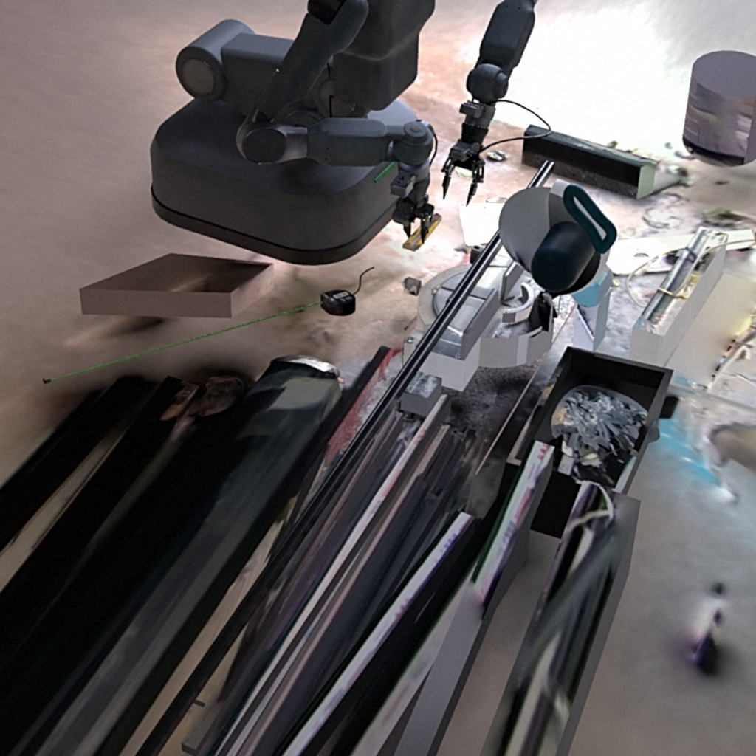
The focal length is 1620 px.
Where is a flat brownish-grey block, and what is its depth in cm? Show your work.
Position in the image: (195, 293)
Opposite edges: (93, 283), (273, 287)
Apparent size = √((273 − 93)² + (287 − 283)²) = 180 px
True size ≈ 43.7 cm
Depth = focal length × true size / apparent size = 1620 × 43.7 / 180 = 393.3 cm
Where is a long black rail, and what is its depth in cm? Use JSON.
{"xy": [345, 467], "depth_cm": 333.1}
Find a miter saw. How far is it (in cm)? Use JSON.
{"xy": [495, 320], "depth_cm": 375.6}
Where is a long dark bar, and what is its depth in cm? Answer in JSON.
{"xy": [335, 569], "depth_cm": 315.5}
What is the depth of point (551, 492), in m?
3.269
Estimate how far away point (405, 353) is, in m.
3.716
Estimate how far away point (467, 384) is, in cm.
371.1
